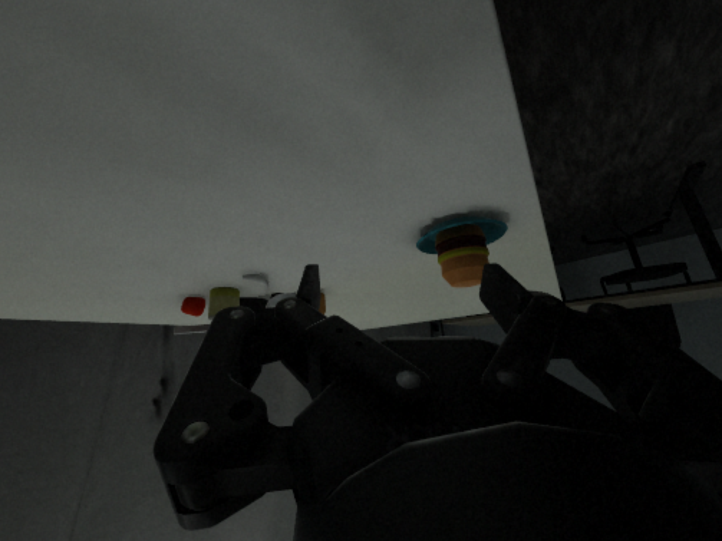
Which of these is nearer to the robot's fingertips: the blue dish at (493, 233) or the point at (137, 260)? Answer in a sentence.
Looking at the blue dish and the point at (137, 260), the one closer to the robot's fingers is the blue dish.
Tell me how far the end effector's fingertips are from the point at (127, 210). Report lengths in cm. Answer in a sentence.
The straight-line distance between the gripper tips and the point at (127, 210) is 22.4 cm.
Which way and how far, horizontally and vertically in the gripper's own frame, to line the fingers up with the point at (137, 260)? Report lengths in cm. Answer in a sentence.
To line the gripper up with the point at (137, 260) in its own frame, it should move 27.5 cm left and 6.8 cm down.
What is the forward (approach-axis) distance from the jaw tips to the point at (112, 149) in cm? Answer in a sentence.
Measured along the approach axis, the fingertips are short of the point at (112, 149) by 3.4 cm.
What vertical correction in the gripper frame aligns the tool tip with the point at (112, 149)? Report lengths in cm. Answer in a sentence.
For the arm to point straight at the point at (112, 149), its up/down shift in gripper coordinates is 6.3 cm up.
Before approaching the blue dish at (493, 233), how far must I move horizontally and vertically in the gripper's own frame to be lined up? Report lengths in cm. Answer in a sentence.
The in-plane displacement from the gripper axis to the blue dish at (493, 233) amounts to 13.2 cm right and 3.4 cm down.
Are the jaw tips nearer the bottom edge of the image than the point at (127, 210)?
Yes.
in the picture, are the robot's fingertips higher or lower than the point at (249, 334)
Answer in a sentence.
The robot's fingertips are higher in the picture.
